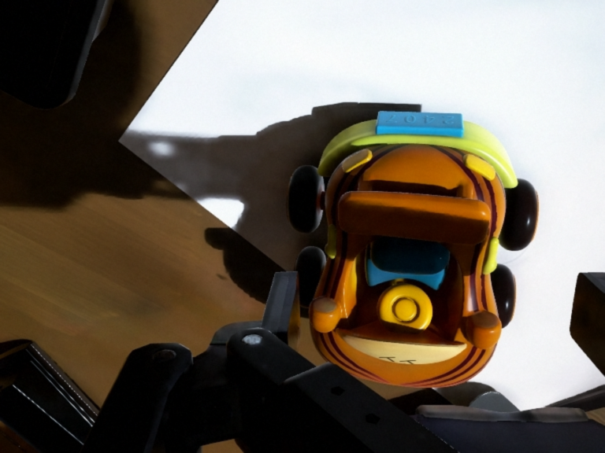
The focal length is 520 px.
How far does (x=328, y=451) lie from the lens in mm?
99

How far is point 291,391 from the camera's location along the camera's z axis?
0.309 feet

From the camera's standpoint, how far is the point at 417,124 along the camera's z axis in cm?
18.9

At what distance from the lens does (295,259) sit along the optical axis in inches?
10.41

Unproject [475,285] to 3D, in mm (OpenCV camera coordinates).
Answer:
(64, 22, 194)

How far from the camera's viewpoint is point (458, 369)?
0.21 metres

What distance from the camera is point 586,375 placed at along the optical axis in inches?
10.64

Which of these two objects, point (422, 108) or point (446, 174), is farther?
point (422, 108)

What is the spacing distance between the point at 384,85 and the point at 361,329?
0.317 feet

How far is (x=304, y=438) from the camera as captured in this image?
9.4 cm

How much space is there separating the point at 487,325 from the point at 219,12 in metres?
0.16

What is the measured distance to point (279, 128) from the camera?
22.6 cm

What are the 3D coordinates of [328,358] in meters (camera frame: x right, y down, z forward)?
(0.011, 0.055, 0.221)

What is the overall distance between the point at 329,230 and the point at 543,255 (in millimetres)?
107

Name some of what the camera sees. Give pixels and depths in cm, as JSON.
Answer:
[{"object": "orange toy car", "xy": [451, 197], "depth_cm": 16.4}]

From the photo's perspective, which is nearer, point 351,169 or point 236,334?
point 236,334

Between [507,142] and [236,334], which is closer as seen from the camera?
[236,334]

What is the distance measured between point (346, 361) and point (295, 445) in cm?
12.2
